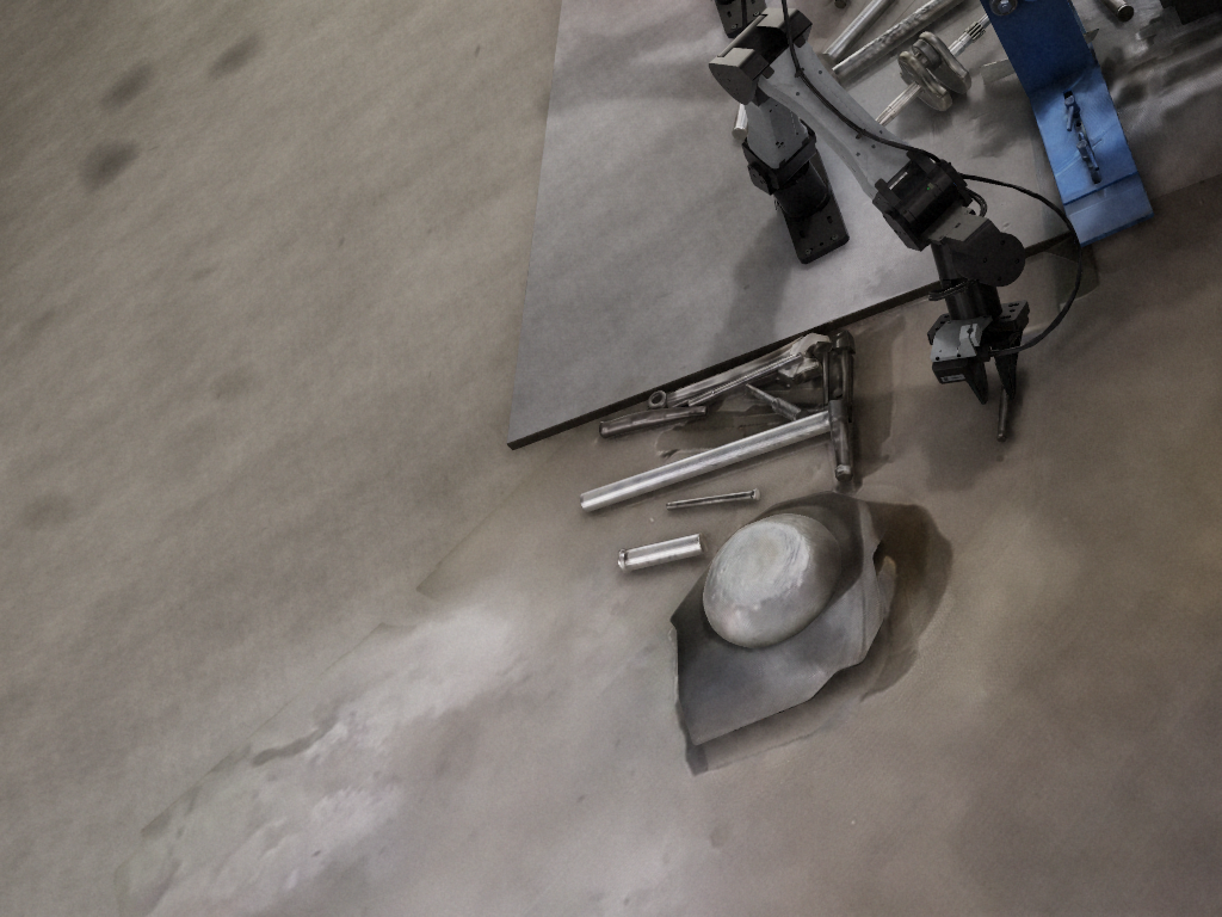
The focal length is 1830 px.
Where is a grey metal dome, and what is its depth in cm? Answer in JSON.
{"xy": [802, 570], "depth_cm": 198.5}
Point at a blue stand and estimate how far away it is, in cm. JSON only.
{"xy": [1088, 121], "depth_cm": 219.4}
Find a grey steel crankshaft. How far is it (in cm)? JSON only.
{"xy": [920, 82], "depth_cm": 232.4}
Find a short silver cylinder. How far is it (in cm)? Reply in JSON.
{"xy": [643, 557], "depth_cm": 217.0}
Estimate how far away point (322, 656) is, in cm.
240.6
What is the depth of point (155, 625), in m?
2.635
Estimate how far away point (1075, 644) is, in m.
1.824
